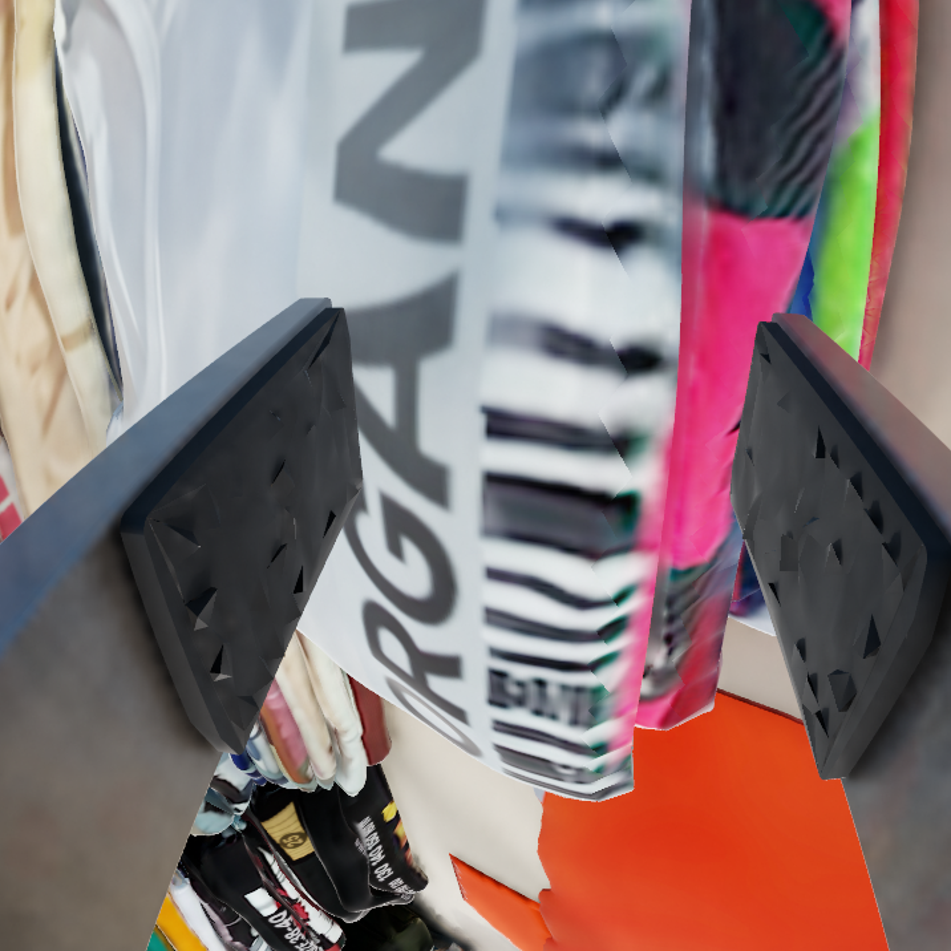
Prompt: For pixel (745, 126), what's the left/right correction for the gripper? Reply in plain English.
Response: Approximately 29 mm right.

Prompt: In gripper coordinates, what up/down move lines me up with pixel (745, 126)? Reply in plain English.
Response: The up/down move of the end effector in its own frame that lines it up with pixel (745, 126) is 32 mm up.

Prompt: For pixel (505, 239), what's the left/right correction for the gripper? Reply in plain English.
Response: Approximately 6 mm left.

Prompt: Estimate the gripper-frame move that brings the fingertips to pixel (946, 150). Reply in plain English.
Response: Move 99 mm right, 32 mm up and 89 mm forward.

